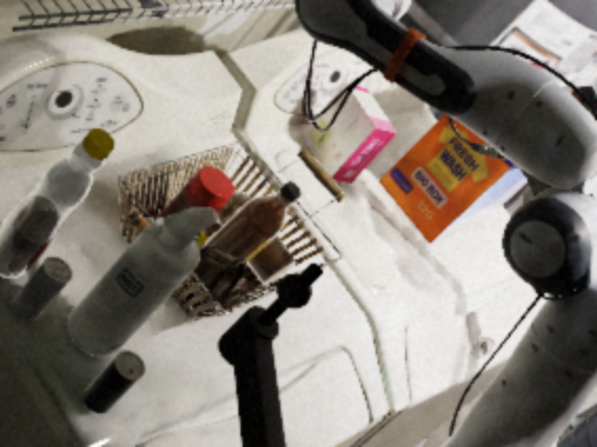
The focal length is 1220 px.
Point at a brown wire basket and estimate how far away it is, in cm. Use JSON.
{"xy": [133, 220], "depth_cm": 164.1}
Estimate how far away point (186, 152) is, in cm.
204.4
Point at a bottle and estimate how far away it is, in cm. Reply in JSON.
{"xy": [262, 224], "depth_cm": 180.7}
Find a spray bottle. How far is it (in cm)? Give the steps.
Position in the image: (129, 277)
Opposite edges: (120, 255), (168, 297)
Span in pixels = √((168 − 120)² + (297 − 255)²) = 64 px
Actual span ≈ 8.0 cm
Distance = focal length × actual span ÷ span in pixels = 1220 × 8.0 ÷ 64 = 152.5 cm
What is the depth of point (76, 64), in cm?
175.9
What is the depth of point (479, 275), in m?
2.387
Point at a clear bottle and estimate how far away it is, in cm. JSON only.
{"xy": [45, 211], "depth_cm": 154.6}
